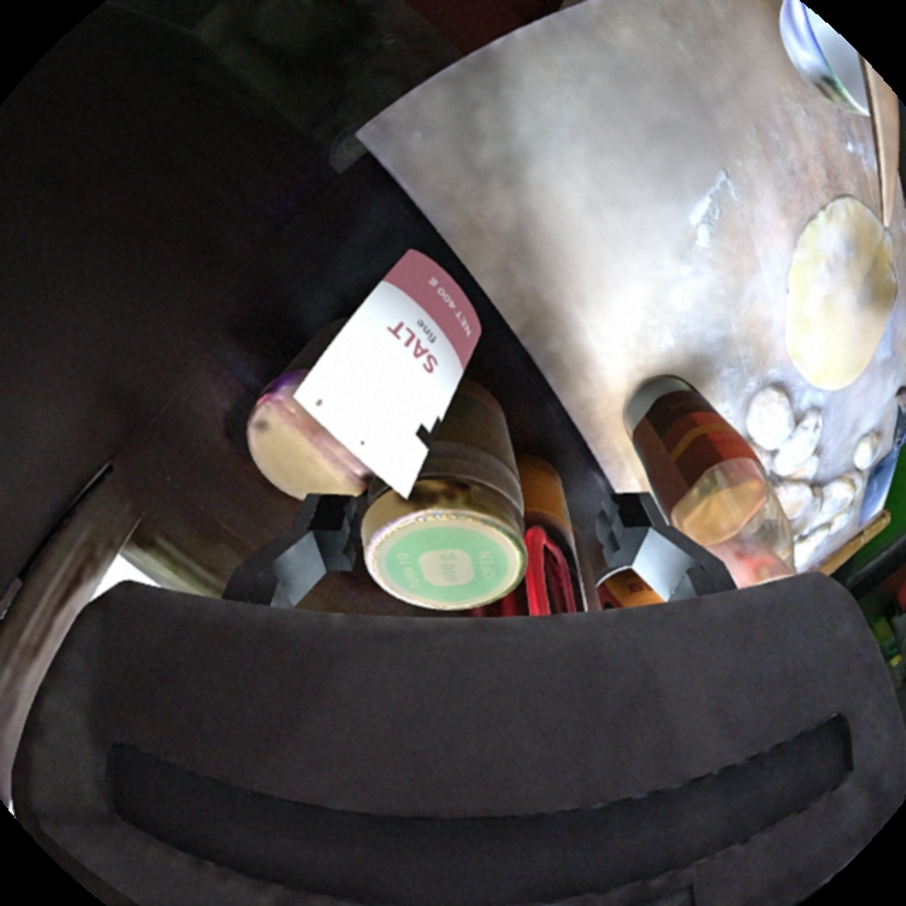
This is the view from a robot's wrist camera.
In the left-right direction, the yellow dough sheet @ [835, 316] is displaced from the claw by 34.2cm right.
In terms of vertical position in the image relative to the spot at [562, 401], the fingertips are further down.
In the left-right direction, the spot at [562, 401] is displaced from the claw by 7.5cm right.
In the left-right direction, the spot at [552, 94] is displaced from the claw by 5.1cm right.
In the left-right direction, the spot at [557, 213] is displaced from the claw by 5.6cm right.
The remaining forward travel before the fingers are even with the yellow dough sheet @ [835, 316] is 16.5cm.
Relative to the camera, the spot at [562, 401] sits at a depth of 29.1cm.
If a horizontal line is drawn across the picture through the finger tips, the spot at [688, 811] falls below it.
